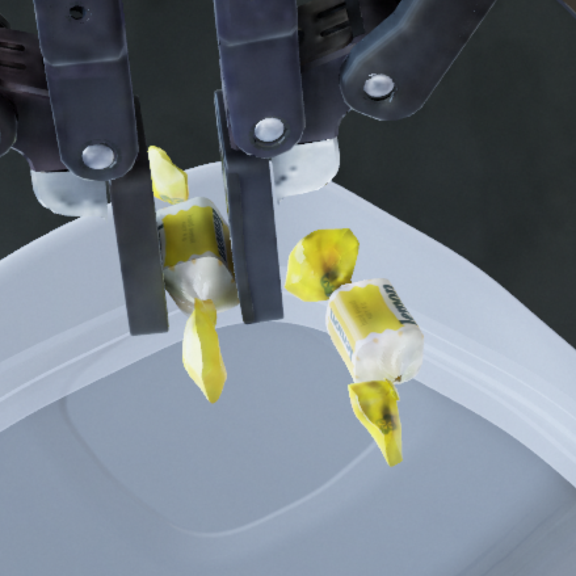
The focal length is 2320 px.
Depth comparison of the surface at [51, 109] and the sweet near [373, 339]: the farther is the sweet near [373, 339].
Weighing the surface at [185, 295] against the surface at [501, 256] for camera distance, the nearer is the surface at [185, 295].
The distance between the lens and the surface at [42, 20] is 0.347 m.
